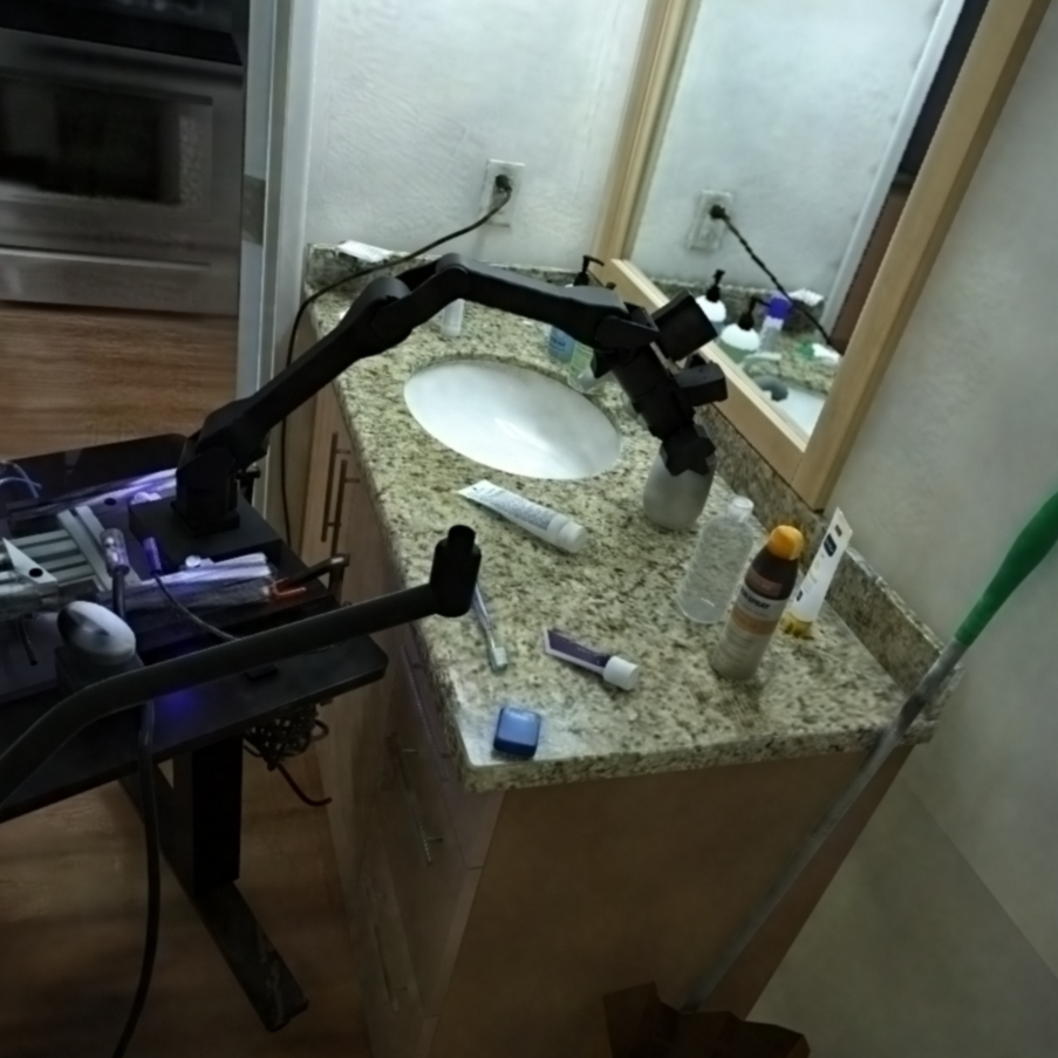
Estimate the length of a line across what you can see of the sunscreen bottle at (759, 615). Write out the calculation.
Physical span ≈ 5.1 cm
Opposite edges: (733, 605), (777, 623)
Span in pixels = sqrt((777 - 733)^2 + (623 - 605)^2) = 48 px
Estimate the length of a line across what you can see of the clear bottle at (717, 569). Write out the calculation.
Physical span ≈ 6.0 cm
Opposite edges: (691, 560), (740, 578)
Span in pixels = sqrt((740 - 691)^2 + (578 - 560)^2) = 52 px
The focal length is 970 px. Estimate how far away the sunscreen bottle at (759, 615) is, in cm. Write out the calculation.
Depth = focal length * physical span / span in pixels = 970 * 5.1 / 48 = 103.1 cm
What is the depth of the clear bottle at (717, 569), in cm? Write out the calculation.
Depth = focal length * physical span / span in pixels = 970 * 6.0 / 52 = 111.9 cm
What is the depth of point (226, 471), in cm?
116.1
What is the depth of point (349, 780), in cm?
163.2
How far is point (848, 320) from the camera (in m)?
1.254
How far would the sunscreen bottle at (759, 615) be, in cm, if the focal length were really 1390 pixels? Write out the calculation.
Depth = focal length * physical span / span in pixels = 1390 * 5.1 / 48 = 147.7 cm
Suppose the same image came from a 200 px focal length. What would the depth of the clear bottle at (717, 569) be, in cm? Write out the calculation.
Depth = focal length * physical span / span in pixels = 200 * 6.0 / 52 = 23.1 cm
